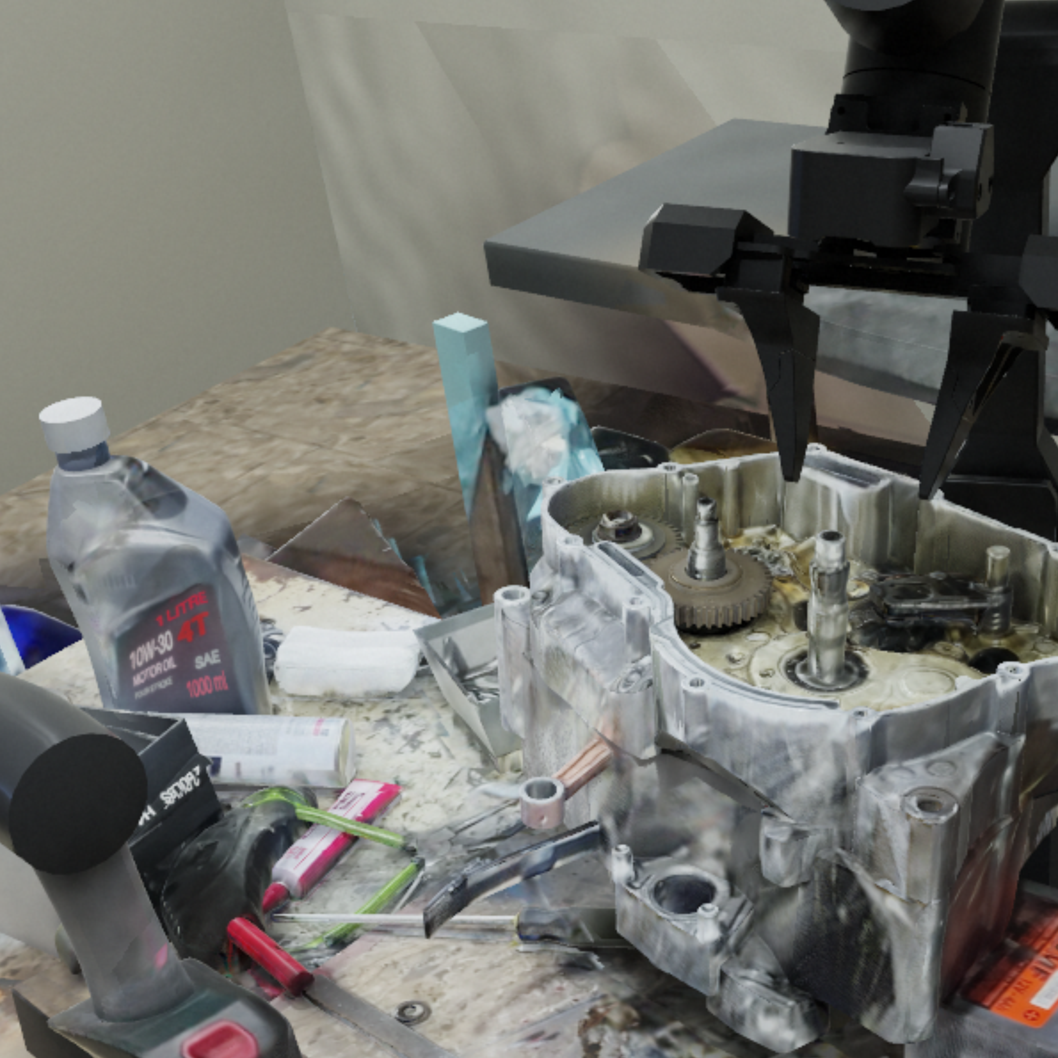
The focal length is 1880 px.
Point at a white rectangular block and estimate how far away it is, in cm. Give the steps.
Location: (329, 669)
Opposite edges: (275, 659), (417, 666)
Span in pixels = sqrt((417 - 275)**2 + (666 - 659)**2) = 142 px
True span ~ 9.2 cm
Distance from the camera = focal length * true span / span in pixels = 1880 * 9.2 / 142 = 121.8 cm
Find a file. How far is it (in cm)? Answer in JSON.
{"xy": [424, 1049], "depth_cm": 87.4}
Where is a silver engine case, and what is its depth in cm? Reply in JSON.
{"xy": [859, 852], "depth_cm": 74.7}
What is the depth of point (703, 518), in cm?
83.5
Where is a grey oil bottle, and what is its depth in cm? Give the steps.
Location: (155, 539)
Opposite edges: (74, 617), (243, 566)
Span in pixels = sqrt((243 - 74)**2 + (617 - 566)**2) = 177 px
True span ~ 10.4 cm
Distance from the camera = focal length * true span / span in pixels = 1880 * 10.4 / 177 = 110.5 cm
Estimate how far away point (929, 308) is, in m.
1.778
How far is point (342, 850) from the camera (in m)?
1.049
